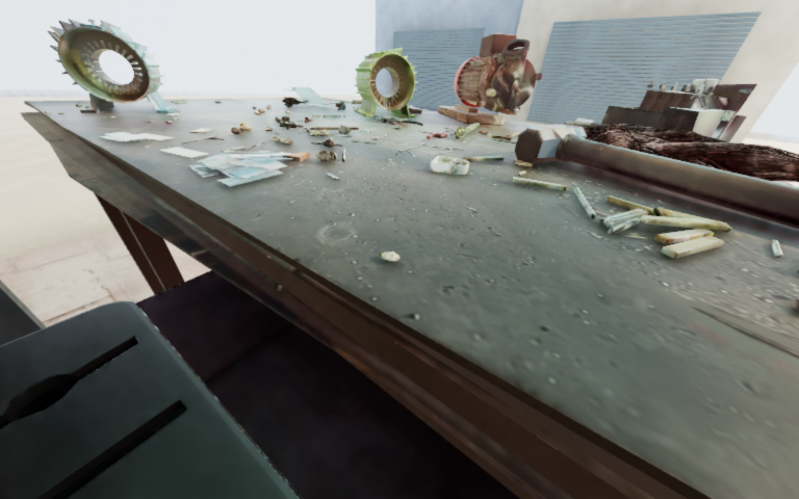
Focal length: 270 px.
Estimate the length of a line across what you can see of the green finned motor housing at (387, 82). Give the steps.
True span ≈ 16.3 cm
Edge pixels: (355, 82), (417, 82)
Span in the image = 417 - 355 = 62 px
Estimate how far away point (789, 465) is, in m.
0.073
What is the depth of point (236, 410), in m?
0.275
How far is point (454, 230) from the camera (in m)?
0.178
